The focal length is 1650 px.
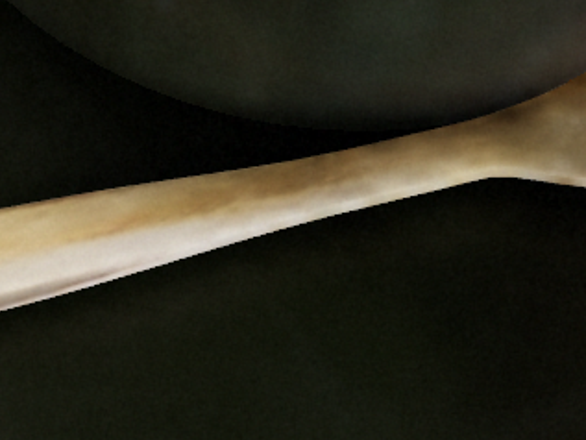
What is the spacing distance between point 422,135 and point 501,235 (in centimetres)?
2.3

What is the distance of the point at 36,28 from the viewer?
307mm

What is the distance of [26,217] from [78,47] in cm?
4.0

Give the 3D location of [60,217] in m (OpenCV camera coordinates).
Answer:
(-0.039, 0.000, 0.277)

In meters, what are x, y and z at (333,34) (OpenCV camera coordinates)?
(0.007, -0.030, 0.268)

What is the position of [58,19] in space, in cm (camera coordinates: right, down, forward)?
(-4.3, -3.6, 29.6)

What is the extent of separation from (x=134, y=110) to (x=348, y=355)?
0.06 m

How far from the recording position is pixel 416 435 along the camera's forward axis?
27.4 cm

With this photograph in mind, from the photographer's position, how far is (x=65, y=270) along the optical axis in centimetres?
27.1

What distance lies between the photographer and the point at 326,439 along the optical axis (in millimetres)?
271

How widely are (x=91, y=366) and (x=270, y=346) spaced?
3.0 centimetres

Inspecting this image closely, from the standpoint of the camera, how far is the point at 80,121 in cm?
29.8

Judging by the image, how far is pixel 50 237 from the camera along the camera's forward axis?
27.5 cm

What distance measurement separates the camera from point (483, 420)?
0.28 metres

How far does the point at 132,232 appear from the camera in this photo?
27.7 cm

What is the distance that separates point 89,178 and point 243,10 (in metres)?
0.05

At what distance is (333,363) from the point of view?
279mm

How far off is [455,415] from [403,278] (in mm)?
27
